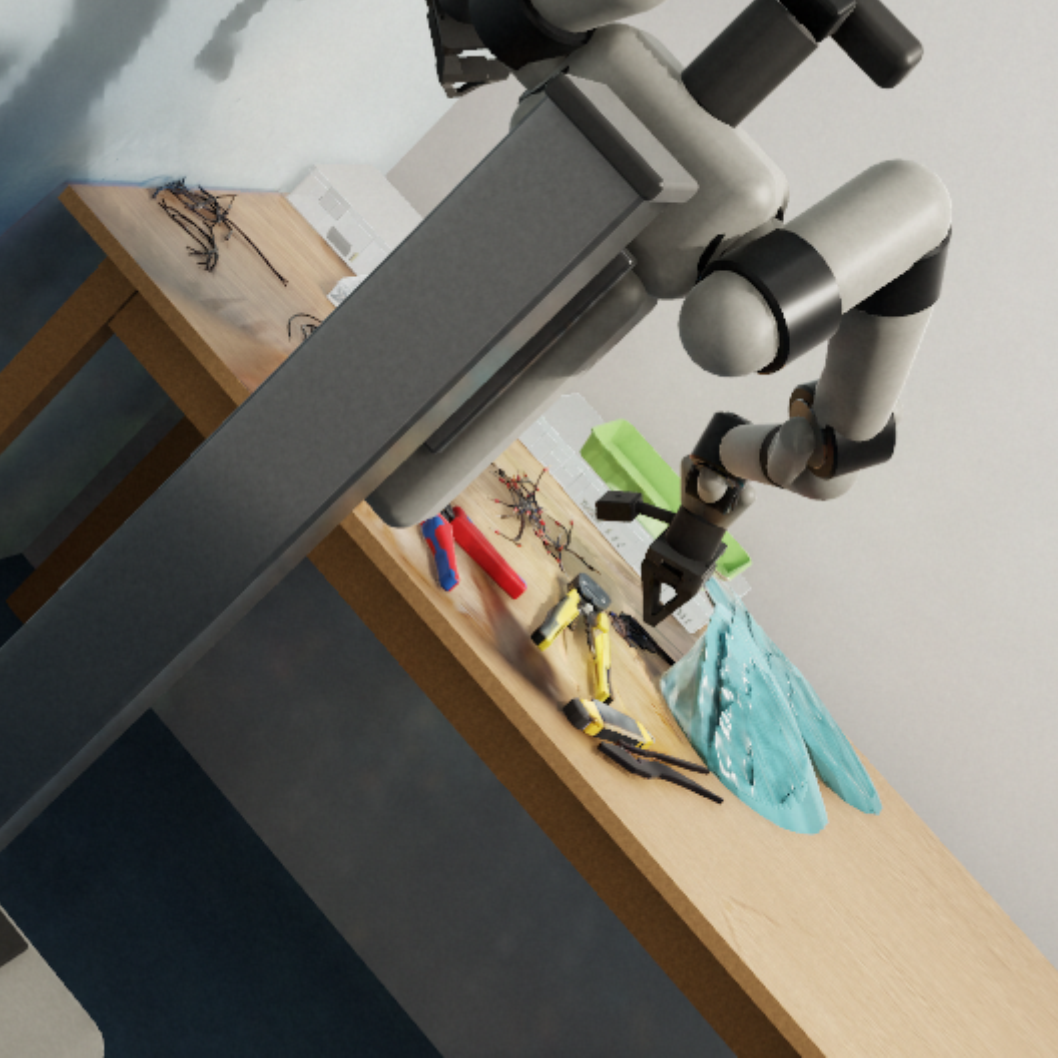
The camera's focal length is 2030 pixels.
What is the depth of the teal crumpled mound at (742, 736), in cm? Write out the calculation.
Physical size ≈ 22.3 cm
Edge pixels: (695, 641), (790, 831)
Size in pixels = √((790 − 695)² + (831 − 641)²) = 212 px
Distance = focal length × physical size ÷ size in pixels = 2030 × 22.3 ÷ 212 = 213.5 cm
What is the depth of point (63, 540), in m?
2.94
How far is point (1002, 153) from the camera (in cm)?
248.7
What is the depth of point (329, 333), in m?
1.47
